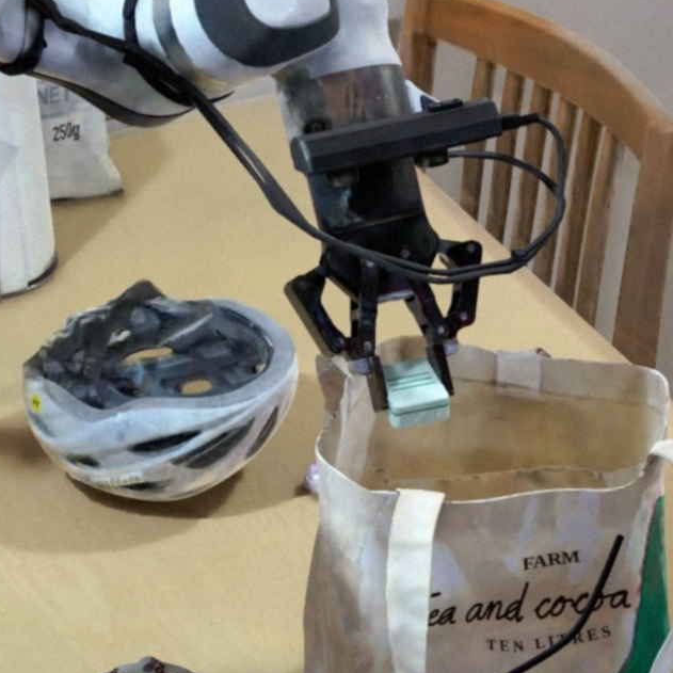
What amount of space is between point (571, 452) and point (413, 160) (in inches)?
11.20

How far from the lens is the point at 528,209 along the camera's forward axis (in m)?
3.060

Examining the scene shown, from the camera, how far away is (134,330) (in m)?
2.521

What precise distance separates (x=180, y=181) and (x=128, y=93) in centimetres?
109.0

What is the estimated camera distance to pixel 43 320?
2.714 meters

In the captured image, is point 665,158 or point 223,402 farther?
point 665,158

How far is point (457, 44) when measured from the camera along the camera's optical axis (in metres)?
3.089

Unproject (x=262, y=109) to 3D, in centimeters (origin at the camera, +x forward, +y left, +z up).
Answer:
(308.8, 8.3, 25.5)

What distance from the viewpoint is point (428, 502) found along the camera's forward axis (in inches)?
70.19

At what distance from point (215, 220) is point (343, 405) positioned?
963 millimetres

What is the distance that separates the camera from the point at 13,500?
96.36 inches

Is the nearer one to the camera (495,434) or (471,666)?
(471,666)

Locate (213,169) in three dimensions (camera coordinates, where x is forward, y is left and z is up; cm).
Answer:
(297.1, 13.2, 18.1)

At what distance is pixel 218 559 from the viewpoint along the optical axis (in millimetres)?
2357

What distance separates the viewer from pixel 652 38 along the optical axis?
11.009ft

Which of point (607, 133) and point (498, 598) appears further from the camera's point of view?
point (607, 133)

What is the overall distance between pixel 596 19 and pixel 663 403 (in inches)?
56.55
